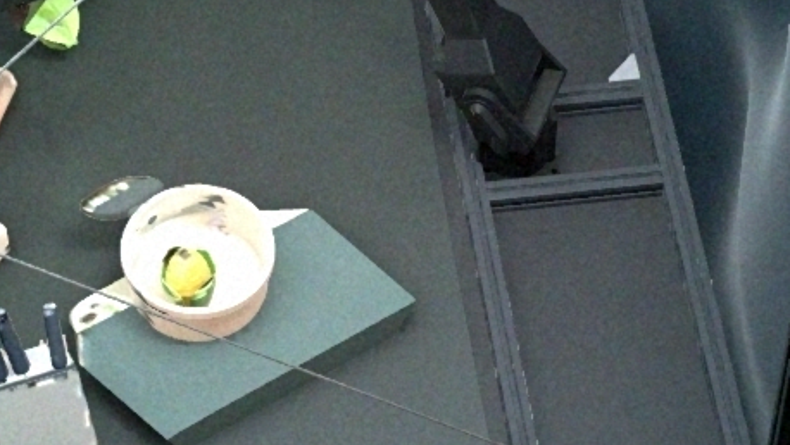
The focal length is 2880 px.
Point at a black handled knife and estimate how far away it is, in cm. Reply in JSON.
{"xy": [59, 357], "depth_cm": 218.2}
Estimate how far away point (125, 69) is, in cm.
253.1
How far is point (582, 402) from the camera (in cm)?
232.8
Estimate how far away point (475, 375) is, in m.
2.341
